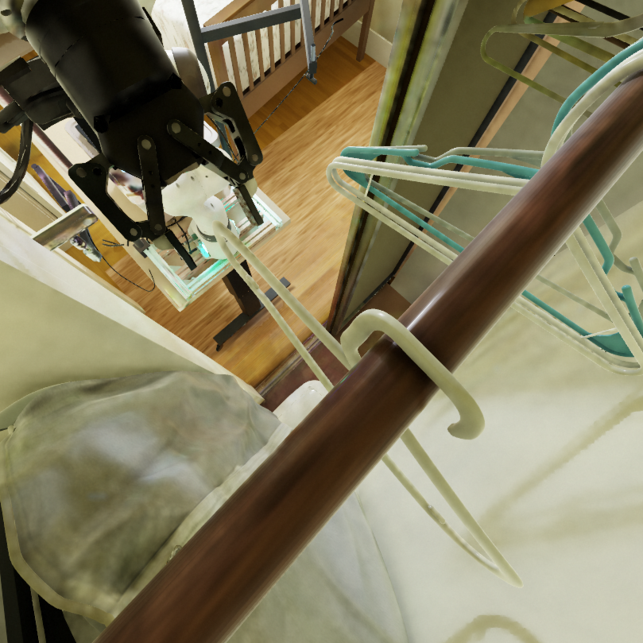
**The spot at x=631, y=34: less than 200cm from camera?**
Yes

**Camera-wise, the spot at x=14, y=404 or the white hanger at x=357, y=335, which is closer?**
The white hanger at x=357, y=335

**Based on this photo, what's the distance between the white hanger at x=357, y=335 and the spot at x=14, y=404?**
33.6cm

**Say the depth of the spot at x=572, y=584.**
25.6cm

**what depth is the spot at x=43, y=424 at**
24.5cm

